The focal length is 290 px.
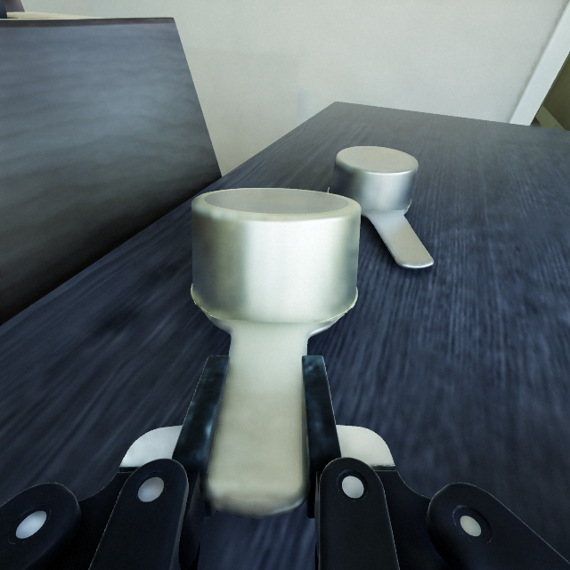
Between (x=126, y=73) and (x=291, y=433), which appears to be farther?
(x=126, y=73)

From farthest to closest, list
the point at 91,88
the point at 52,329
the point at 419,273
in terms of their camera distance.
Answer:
the point at 91,88, the point at 419,273, the point at 52,329

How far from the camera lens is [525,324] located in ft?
0.519

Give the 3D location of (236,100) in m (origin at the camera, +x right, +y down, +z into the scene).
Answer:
(-0.221, -0.843, 1.316)

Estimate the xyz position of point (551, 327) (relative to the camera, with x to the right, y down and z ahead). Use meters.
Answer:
(0.145, 0.023, 0.157)

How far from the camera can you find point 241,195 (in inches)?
5.59

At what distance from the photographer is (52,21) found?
18.5 centimetres

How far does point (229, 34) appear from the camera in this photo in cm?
116.2

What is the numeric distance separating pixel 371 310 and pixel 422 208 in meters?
0.137

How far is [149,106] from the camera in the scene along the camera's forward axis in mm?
235

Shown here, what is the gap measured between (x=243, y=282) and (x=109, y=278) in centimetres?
11.1

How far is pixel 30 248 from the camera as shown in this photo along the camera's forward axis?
203 millimetres

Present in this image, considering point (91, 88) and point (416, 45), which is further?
point (416, 45)

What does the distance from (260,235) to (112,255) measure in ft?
0.452

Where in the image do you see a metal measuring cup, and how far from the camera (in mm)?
(368, 166), 221 mm

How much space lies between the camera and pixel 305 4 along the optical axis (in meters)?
1.010

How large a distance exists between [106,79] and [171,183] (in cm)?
8.4

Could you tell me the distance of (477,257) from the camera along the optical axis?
20.1cm
